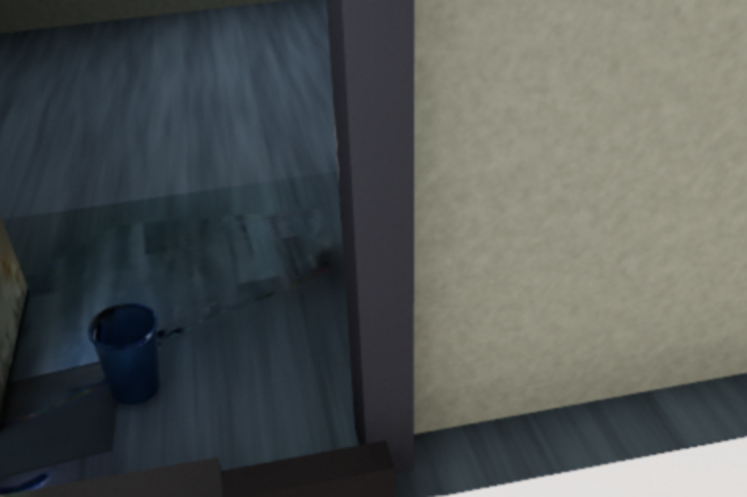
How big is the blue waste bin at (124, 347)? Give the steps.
Real size: about 24.1 cm
Opposite edges: (121, 303), (126, 404)
Size in pixels = sqrt((126 - 121)^2 + (404 - 303)^2) = 101 px
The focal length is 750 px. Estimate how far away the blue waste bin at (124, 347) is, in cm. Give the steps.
Distance from the camera = focal length * real size / size in pixels = 750 * 24.1 / 101 = 179.0 cm
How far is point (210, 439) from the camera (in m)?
1.700
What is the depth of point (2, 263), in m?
1.966
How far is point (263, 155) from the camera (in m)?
2.771
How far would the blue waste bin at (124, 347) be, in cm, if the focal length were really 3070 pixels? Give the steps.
Distance from the camera = focal length * real size / size in pixels = 3070 * 24.1 / 101 = 732.5 cm
